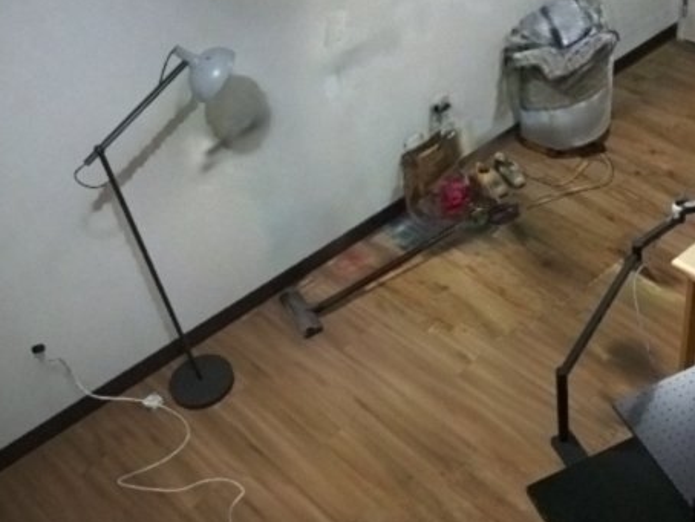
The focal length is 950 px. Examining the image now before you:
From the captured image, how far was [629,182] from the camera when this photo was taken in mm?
4309

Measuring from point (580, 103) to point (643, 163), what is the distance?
41.6 cm

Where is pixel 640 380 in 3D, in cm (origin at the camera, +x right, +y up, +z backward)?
(109.6, -44.6, -350.7)

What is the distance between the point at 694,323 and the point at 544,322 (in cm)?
77.9

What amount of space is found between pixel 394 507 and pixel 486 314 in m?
0.956

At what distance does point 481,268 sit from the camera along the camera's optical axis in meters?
4.082

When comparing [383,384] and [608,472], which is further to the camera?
[383,384]

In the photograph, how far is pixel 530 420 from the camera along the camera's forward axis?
11.378 ft

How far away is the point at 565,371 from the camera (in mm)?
2300

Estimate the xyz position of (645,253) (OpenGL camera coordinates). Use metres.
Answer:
(1.258, 0.032, -3.973)

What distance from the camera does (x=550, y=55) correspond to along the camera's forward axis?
13.889 ft

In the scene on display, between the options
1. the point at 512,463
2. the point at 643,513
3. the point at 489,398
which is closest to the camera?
the point at 643,513

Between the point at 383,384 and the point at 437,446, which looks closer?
the point at 437,446

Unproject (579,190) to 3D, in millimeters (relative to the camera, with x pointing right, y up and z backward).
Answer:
(1064, 323, -4333)

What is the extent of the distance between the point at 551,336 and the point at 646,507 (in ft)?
4.840

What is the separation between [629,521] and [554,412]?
3.926 ft

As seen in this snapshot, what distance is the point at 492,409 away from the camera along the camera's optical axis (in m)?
3.534

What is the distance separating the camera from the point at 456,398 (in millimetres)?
3601

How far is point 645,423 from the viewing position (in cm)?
245.1

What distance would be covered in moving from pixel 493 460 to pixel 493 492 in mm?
133

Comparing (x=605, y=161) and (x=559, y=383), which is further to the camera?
(x=605, y=161)

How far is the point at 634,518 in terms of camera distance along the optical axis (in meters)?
2.284

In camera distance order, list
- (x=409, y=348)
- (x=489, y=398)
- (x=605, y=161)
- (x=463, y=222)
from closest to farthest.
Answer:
(x=489, y=398) < (x=409, y=348) < (x=463, y=222) < (x=605, y=161)
